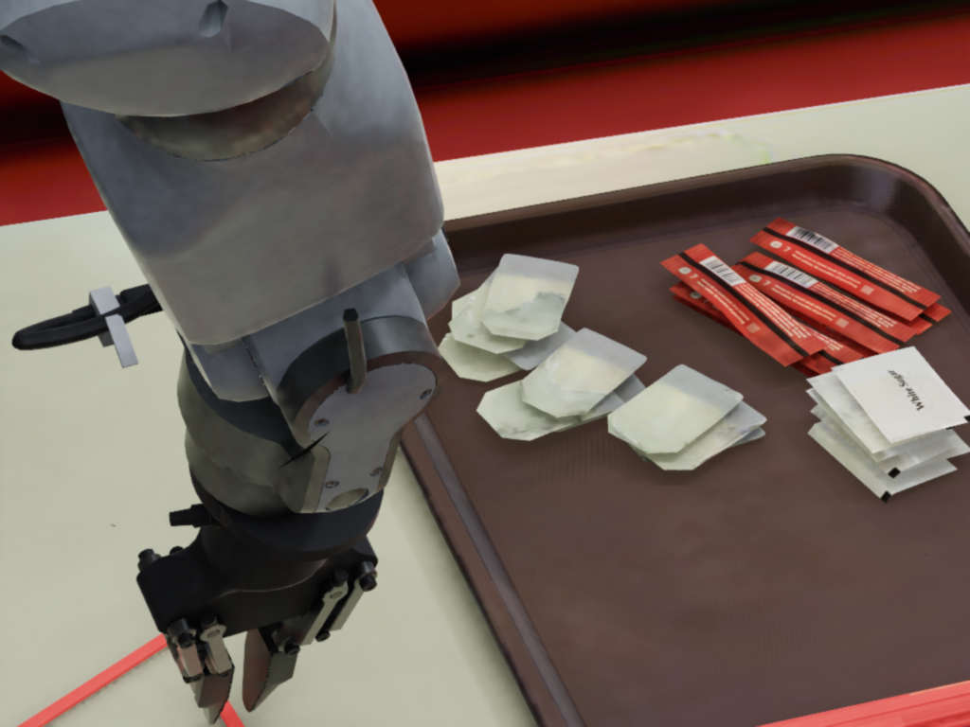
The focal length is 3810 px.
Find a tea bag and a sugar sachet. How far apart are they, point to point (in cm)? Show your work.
Tea bag: pixel (536, 310), depth ~ 176.3 cm
Sugar sachet: pixel (874, 380), depth ~ 171.0 cm
Difference across the image ~ 15.5 cm
Depth difference = 176.3 - 171.0 = 5.3 cm
Distance = sqrt(difference across the image**2 + depth difference**2) = sqrt(15.5**2 + 5.3**2) = 16.4 cm
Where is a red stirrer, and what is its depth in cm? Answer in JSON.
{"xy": [876, 712], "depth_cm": 158.6}
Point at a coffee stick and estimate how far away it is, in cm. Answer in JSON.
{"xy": [745, 303], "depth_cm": 177.9}
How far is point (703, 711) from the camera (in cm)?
159.2
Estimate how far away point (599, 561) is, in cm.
166.3
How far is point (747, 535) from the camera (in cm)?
167.9
